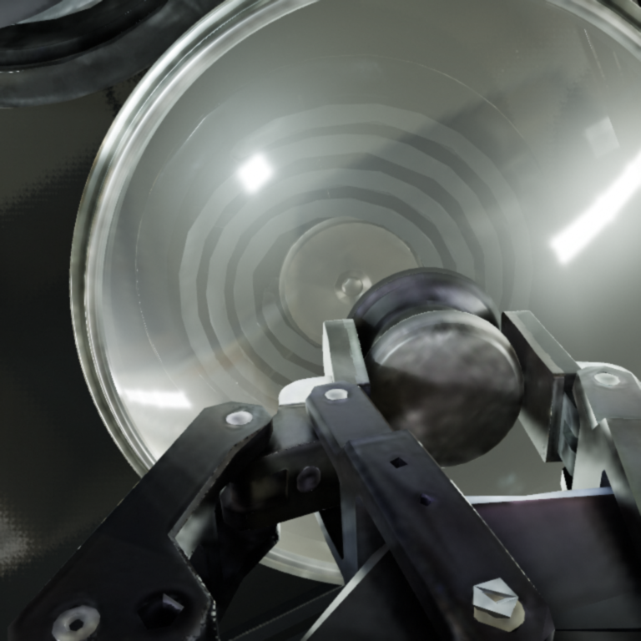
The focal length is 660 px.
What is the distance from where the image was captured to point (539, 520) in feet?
0.309

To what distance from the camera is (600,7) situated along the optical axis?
16.1 cm

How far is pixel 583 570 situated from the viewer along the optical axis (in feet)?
0.275

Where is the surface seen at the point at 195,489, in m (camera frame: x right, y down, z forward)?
(-0.019, 0.025, 0.099)

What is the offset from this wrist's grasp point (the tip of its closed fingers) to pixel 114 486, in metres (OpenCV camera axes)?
(-0.126, 0.071, 0.142)

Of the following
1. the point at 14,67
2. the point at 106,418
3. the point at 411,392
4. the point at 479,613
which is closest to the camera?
the point at 479,613

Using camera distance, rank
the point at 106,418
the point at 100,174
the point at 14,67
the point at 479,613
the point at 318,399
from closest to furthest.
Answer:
1. the point at 479,613
2. the point at 318,399
3. the point at 100,174
4. the point at 106,418
5. the point at 14,67

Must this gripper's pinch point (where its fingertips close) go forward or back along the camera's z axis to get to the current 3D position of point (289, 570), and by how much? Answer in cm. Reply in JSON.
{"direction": "forward", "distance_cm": 5.1}

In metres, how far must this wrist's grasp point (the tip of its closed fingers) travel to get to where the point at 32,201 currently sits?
0.179

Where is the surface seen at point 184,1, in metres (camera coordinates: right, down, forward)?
(-0.049, -0.115, 0.238)

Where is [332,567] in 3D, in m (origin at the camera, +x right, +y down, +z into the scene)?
(0.004, 0.083, 0.222)

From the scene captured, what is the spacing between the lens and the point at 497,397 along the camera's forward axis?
0.492 ft

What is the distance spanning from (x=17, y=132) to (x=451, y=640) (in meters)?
0.250

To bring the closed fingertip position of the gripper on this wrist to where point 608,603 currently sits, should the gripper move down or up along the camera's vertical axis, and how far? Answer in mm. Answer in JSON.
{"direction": "down", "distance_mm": 26}

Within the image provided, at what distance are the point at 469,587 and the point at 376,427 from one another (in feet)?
0.131

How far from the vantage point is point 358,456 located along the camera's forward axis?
0.321 feet

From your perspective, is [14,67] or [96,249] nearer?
[96,249]

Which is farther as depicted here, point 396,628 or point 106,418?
point 106,418

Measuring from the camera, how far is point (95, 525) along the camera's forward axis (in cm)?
32.2

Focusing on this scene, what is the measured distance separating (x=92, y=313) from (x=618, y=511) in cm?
14.3

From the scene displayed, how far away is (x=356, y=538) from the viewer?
0.335 feet

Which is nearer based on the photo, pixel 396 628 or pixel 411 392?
pixel 396 628

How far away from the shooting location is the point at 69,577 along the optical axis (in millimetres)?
84

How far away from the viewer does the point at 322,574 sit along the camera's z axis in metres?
0.225

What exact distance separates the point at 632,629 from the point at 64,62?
0.249 m

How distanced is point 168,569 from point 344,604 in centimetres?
2.3

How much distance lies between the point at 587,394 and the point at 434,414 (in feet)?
0.125
